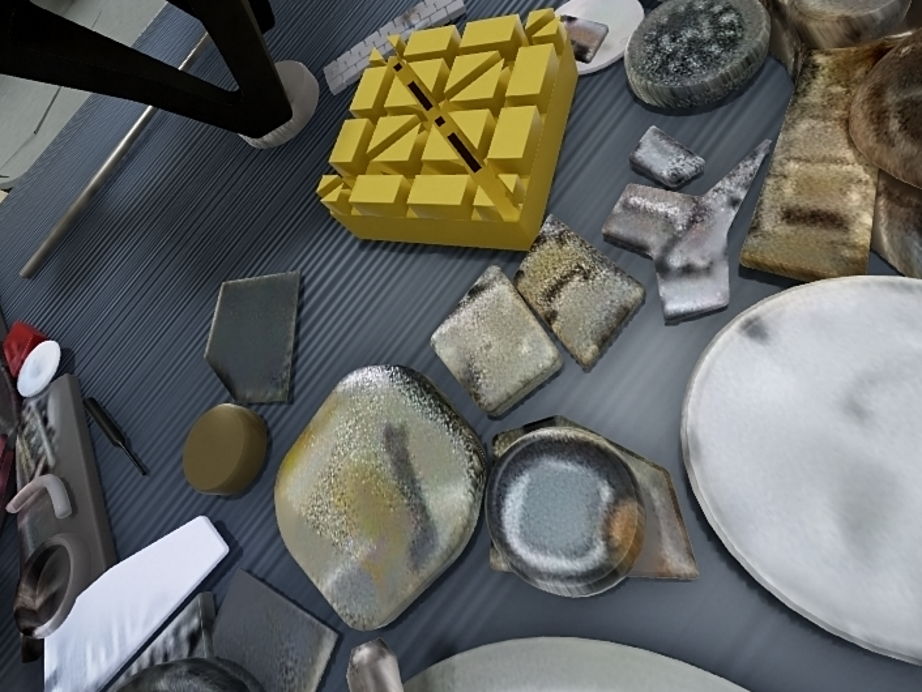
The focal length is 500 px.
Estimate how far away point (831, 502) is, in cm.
6.4
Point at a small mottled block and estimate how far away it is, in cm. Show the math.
Pixel: (556, 282)
Opposite edges: (525, 257), (618, 330)
Span in pixels = √((618 - 525)² + (330 - 257)²) = 118 px
Actual span ≈ 2.5 cm
Distance = focal length · actual span / span in pixels = 500 · 2.5 / 118 = 10.6 cm
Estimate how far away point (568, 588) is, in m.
0.074
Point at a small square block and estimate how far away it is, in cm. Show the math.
Pixel: (473, 337)
Opposite edges: (461, 301), (531, 391)
Span in pixels = √((531 - 461)² + (391 - 301)²) = 114 px
Actual span ≈ 2.4 cm
Distance = focal length · actual span / span in pixels = 500 · 2.4 / 114 = 10.5 cm
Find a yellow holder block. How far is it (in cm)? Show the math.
Pixel: (492, 102)
Opposite edges: (420, 242), (475, 20)
Span in pixels = √((475 - 420)² + (242 - 20)²) = 229 px
Actual span ≈ 5.4 cm
Distance = focal length · actual span / span in pixels = 500 · 5.4 / 229 = 11.8 cm
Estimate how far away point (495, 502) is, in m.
0.084
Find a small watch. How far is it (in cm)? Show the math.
Pixel: (597, 535)
Opposite edges: (485, 519), (674, 489)
Span in pixels = √((674 - 485)² + (519 - 489)²) = 191 px
Actual span ≈ 3.0 cm
Distance = focal length · actual span / span in pixels = 500 · 3.0 / 191 = 7.9 cm
